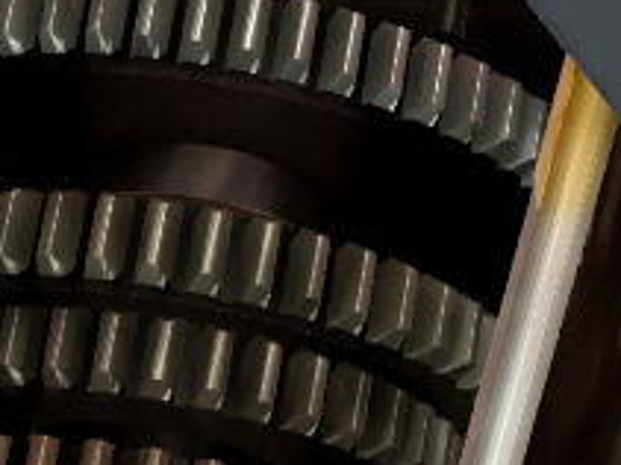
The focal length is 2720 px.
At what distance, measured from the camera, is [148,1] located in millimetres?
623

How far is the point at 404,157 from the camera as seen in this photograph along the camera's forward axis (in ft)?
2.190

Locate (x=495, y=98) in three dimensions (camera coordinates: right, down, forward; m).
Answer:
(0.044, -0.032, 0.651)

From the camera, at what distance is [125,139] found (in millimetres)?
685

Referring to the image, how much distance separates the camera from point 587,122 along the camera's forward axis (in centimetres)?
30.0

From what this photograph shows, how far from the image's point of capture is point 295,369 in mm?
631

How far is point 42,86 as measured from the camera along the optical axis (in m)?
0.660

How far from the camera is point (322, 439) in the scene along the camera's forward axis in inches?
24.94

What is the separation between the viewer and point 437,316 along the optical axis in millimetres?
639

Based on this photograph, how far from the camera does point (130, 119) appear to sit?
0.671 metres
